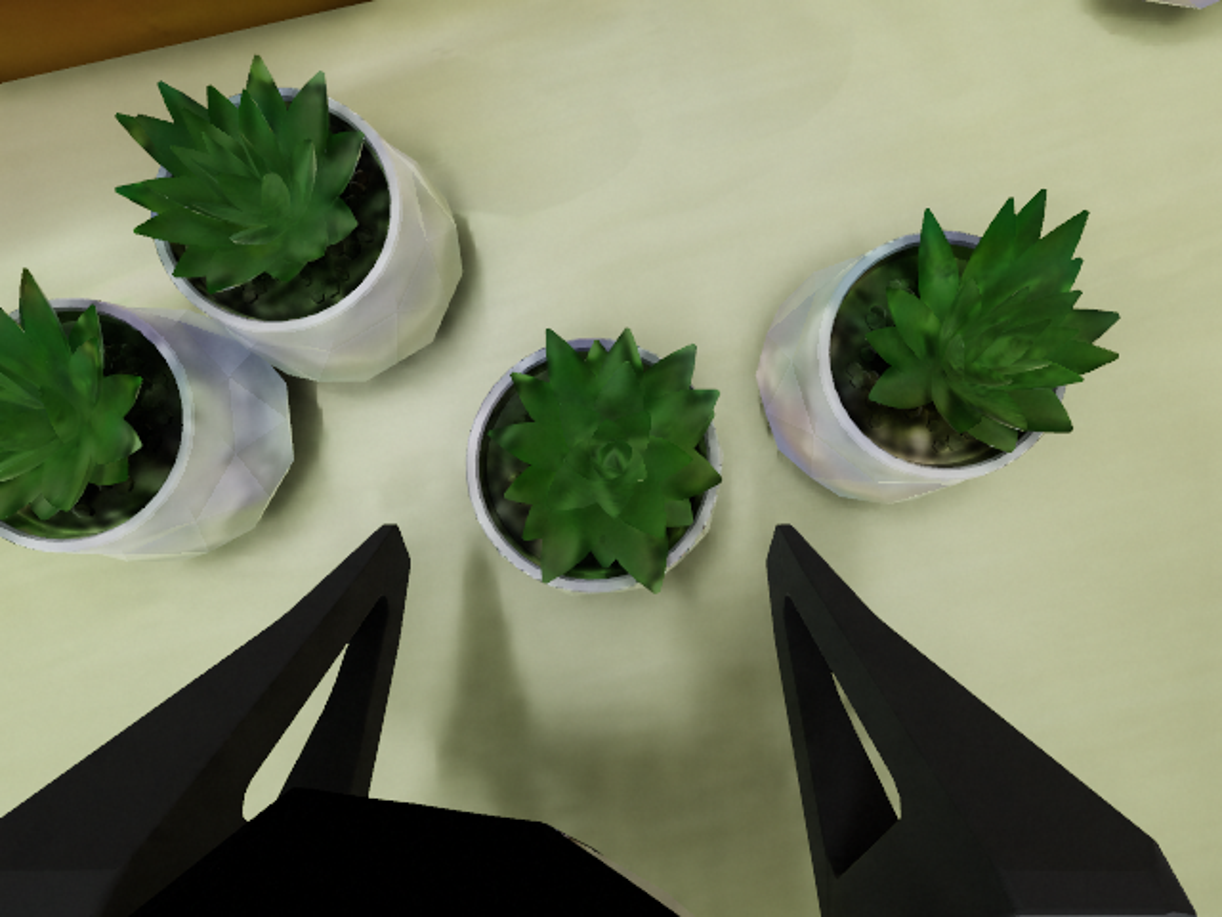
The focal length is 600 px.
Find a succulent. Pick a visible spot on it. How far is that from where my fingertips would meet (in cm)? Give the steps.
Where the fingertips would meet: at (587, 542), depth ≈ 13.4 cm
Succulent: at (581, 428), depth ≈ 11.8 cm
Ahead = object depth - fingertip depth = 11.8 - 13.4 = -1.6 cm
Right of the fingertips ≈ -0.1 cm
Down from the fingertips ≈ -2.4 cm
Straight-line distance = sqrt(ahead^2 + right^2 + down^2) = sqrt((-1.6)^2 + (-0.1)^2 + (-2.4)^2) = 2.9 cm
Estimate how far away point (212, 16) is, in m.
0.172
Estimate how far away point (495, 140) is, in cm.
17.7
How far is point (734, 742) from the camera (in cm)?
17.0
